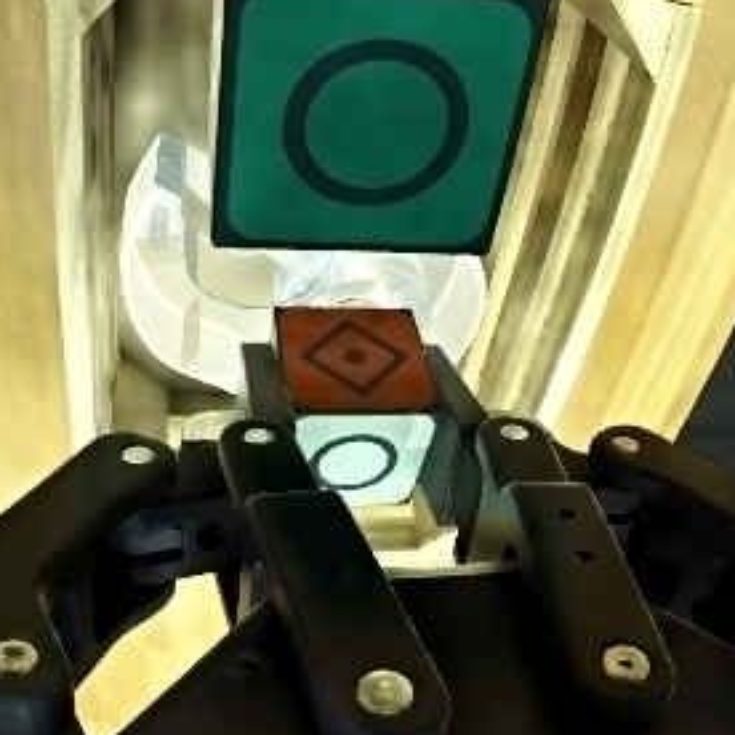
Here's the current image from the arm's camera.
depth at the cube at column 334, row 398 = 148 millimetres.
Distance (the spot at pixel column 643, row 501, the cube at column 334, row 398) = 58 millimetres.
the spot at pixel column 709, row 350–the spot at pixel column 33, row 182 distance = 227 millimetres.
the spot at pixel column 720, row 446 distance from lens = 1597 millimetres.
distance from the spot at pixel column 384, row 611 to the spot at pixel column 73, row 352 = 96 millimetres.
